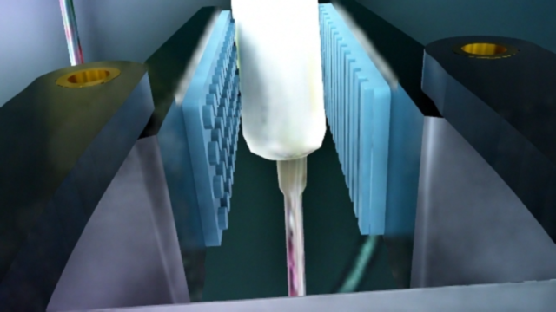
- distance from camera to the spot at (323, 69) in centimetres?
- 10.5 cm
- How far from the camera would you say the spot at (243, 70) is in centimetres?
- 10.7 cm
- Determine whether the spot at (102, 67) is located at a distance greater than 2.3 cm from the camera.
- Yes
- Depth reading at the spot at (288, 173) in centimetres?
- 11.2 cm
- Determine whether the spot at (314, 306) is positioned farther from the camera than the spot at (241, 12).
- No
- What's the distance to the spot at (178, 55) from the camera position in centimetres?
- 7.3 cm
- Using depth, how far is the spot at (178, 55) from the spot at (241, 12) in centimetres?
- 3.6 cm
